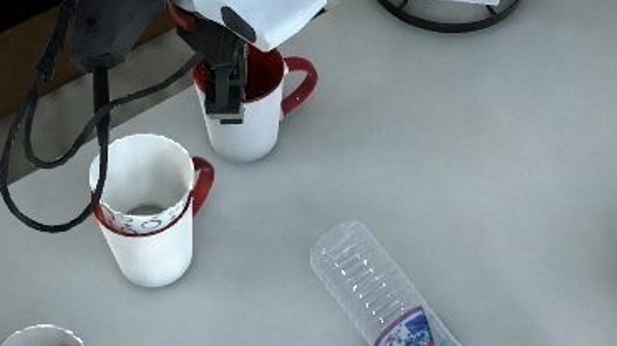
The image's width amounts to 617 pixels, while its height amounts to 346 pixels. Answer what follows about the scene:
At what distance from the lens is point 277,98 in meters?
1.076

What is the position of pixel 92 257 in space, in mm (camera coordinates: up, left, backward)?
(-82, 209, -1076)

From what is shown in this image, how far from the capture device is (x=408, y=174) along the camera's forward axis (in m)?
1.132

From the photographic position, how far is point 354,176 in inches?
44.52

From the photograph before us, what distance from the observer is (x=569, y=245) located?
1087mm

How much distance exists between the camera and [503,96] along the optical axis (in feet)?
3.904

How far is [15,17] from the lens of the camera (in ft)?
7.253

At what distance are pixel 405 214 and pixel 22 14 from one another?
4.423 feet

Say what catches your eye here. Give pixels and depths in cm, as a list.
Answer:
- white mug [170, 262]: 102.4 cm

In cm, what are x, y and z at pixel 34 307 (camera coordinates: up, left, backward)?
(-12.6, 25.7, -104.6)

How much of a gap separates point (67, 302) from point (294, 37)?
1.290 feet

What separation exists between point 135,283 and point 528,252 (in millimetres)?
383

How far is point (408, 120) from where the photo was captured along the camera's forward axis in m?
1.172

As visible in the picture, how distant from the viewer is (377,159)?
1.143m

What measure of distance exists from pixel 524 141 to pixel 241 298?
34.6 centimetres
